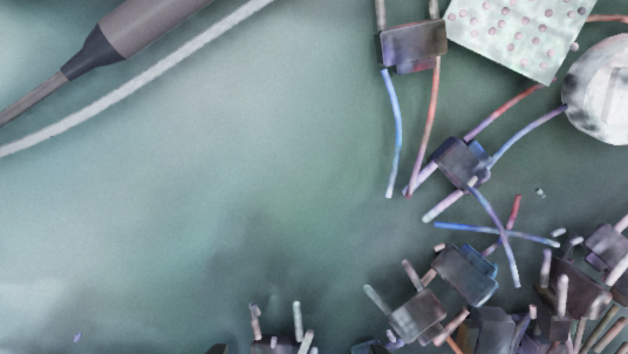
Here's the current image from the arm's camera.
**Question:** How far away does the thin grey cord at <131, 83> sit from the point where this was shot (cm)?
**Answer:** roughly 15.6 cm

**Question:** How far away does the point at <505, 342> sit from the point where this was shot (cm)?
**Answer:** roughly 21.4 cm

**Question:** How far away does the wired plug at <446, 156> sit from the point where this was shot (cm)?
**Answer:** roughly 18.7 cm

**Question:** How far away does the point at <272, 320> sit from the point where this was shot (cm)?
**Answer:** roughly 20.9 cm

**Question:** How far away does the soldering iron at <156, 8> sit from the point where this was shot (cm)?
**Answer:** roughly 14.6 cm

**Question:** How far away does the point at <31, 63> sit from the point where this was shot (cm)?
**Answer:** roughly 16.1 cm

